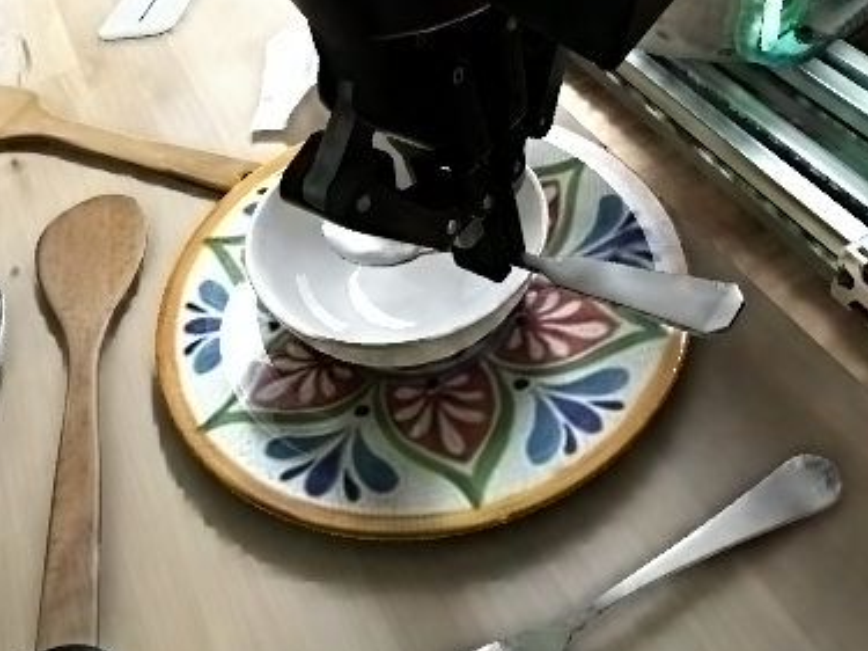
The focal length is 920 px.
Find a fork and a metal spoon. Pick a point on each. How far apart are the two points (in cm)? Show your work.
Fork: pixel (788, 483), depth ≈ 37.0 cm
Metal spoon: pixel (672, 309), depth ≈ 28.1 cm
Offset in the image plane ≈ 11.1 cm
Depth offset = 37.0 − 28.1 = 8.9 cm
Total distance = √(offset in the image plane² + depth offset²) = √(11.1² + 8.9²) = 14.2 cm
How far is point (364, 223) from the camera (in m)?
0.25
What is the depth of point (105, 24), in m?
0.72
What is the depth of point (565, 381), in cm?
41.3
